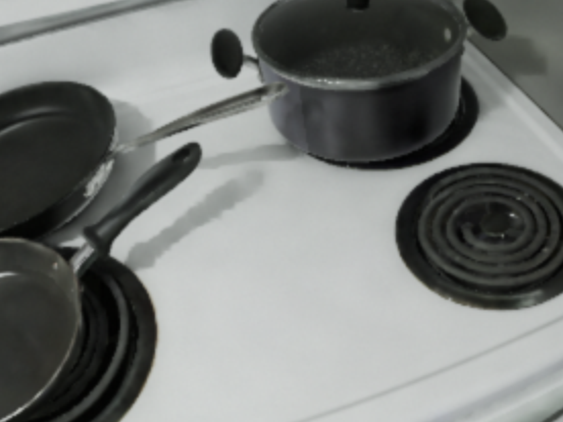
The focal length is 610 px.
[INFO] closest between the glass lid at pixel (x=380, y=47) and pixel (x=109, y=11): The glass lid at pixel (x=380, y=47).
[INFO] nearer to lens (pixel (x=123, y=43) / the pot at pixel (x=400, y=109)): The pot at pixel (x=400, y=109).
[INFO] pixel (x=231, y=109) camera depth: 54 cm.
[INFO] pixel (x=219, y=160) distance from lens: 68 cm.
